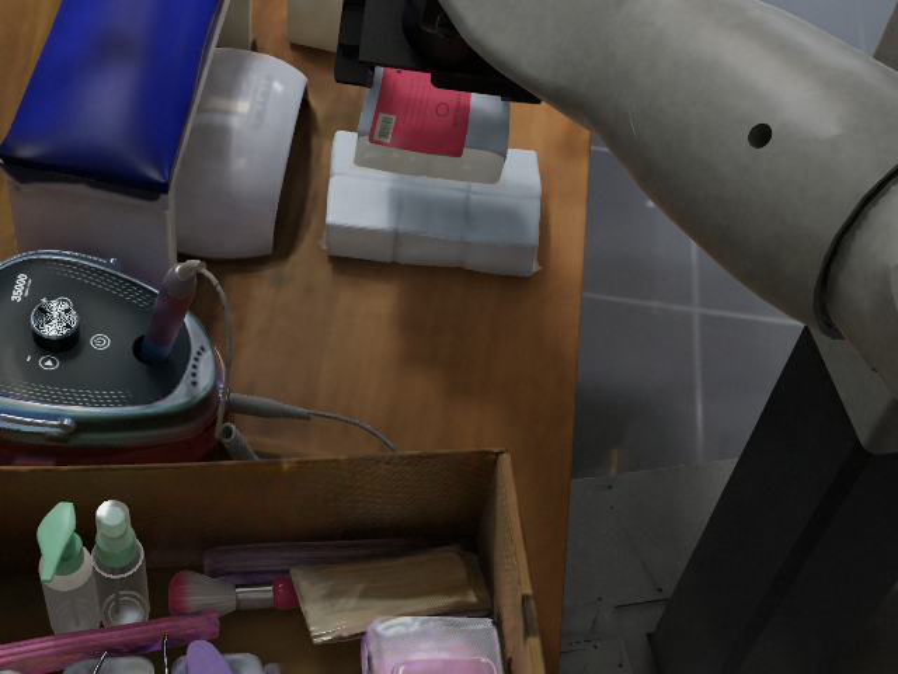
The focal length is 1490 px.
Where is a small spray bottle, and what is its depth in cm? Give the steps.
Position in the image: (124, 589)
Endpoints: (95, 587), (147, 579)
Size in the image = sqrt((147 - 95)^2 + (587 - 579)^2) = 53 px
Physical size: about 2.8 cm
Depth = focal length * physical size / size in the image = 1490 * 2.8 / 53 = 78.7 cm
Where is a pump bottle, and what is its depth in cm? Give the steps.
Position in the image: (55, 544)
Endpoints: (39, 571), (92, 563)
Size in the image = sqrt((92 - 39)^2 + (571 - 563)^2) = 54 px
Physical size: about 2.8 cm
Depth = focal length * physical size / size in the image = 1490 * 2.8 / 54 = 77.3 cm
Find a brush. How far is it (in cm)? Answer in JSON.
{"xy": [228, 600], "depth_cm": 87.2}
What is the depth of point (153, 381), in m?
0.892
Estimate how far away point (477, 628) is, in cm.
85.4
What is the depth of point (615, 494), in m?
1.613
